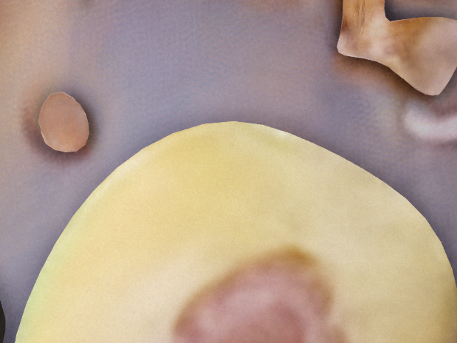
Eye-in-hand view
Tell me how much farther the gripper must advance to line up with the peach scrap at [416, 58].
1.4 inches
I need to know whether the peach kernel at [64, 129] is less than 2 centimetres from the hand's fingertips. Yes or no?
no
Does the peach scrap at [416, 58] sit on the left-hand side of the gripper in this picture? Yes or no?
no
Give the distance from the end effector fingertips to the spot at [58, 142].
1.9 inches
